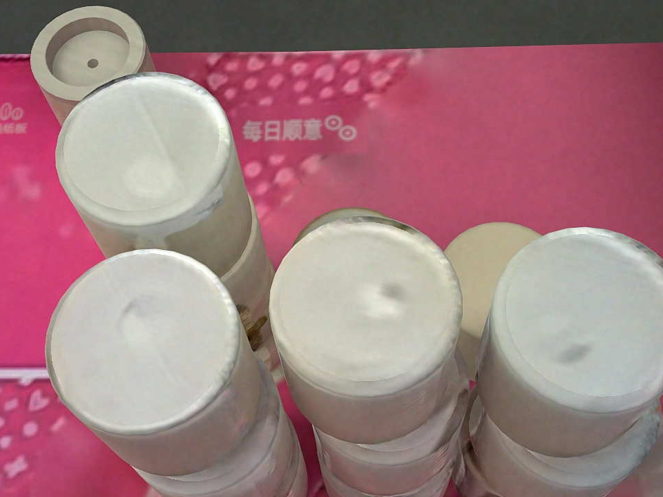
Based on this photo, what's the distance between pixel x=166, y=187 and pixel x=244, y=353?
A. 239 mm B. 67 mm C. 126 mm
C
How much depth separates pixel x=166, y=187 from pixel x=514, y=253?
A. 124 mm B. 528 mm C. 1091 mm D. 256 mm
D
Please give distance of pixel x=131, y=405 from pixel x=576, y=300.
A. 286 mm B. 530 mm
A
